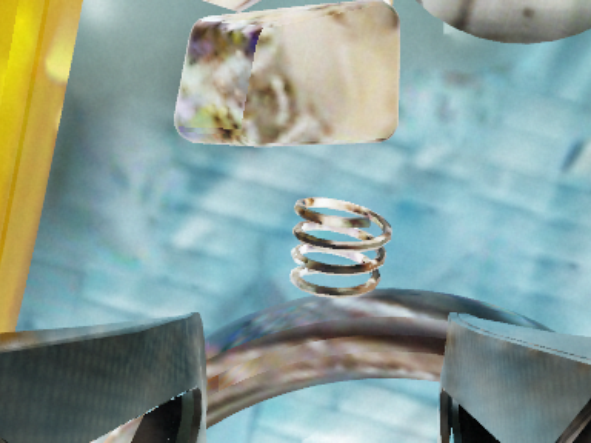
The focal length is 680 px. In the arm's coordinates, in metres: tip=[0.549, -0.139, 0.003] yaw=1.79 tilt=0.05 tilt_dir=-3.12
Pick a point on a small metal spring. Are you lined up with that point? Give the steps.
Small metal spring: pixel (314, 242)
Spot straight below the gripper: (329, 270)
Gap right in the image ≈ -0.003 m
Gap up in the image ≈ 0.006 m
Image right, in the arm's axes = (cos(yaw), sin(yaw)) = (cos(1.79), sin(1.79)) = (-0.217, 0.976)
Image up, in the arm's axes = (-sin(yaw), cos(yaw)) = (-0.976, -0.217)
Move = gap right × image right + gap up × image up = -0.003 × (-0.217, 0.976) + 0.006 × (-0.976, -0.217) = (-0.005, -0.004) m
Target = tip + move = (0.549, -0.139) + (-0.005, -0.004) = (0.544, -0.143) m
Distance to move = √((-0.005)² + (-0.004)²) = 0.006 m
Lined up (within 0.02 m)? 0.006 < 0.02, so yes
